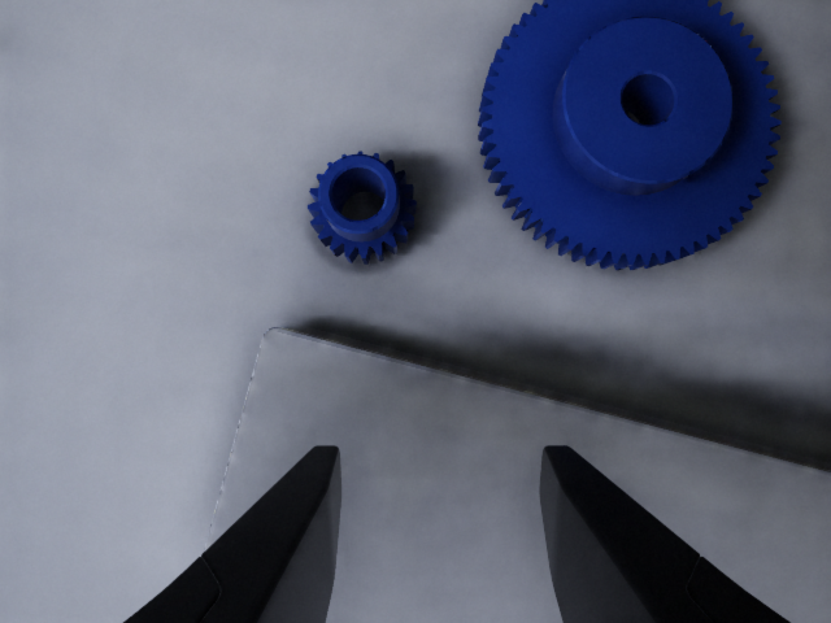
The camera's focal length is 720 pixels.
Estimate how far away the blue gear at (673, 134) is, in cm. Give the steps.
Real size ≈ 6.3 cm
Opposite edges: (477, 134), (780, 134)
Size in the image = 780 - 477 = 303 px
Distance = focal length · real size / size in the image = 720 · 6.3 / 303 = 15.0 cm
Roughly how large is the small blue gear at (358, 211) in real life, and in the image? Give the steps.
Real size ≈ 2.3 cm
Opposite edges: (324, 245), (399, 171)
Size in the image = √((399 - 324)² + (245 - 171)²) = 105 px
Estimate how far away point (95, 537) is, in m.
0.153
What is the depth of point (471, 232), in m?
0.158
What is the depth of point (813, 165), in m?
0.160
